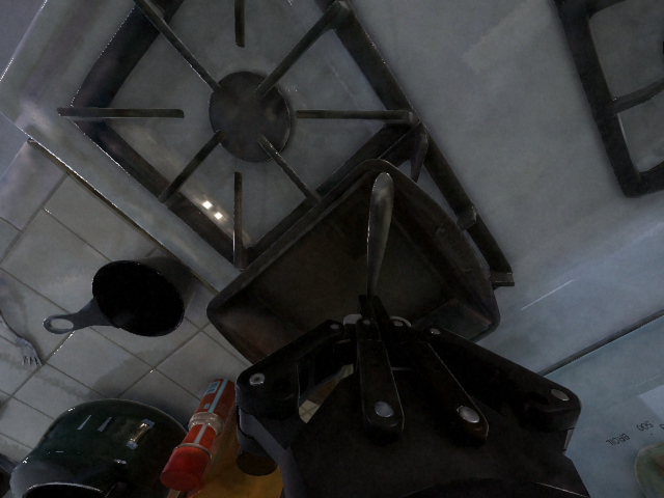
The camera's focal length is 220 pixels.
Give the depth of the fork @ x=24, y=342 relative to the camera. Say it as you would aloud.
Three hundred ten millimetres.
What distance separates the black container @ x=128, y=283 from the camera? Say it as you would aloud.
Two hundred sixty-four millimetres.
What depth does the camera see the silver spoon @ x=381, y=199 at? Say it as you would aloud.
One hundred forty-one millimetres.
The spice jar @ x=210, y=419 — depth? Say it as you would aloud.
Two hundred eighty-five millimetres.
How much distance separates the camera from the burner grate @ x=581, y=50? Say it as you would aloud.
Two hundred two millimetres.
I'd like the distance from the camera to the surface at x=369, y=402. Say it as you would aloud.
Sixty-nine millimetres.
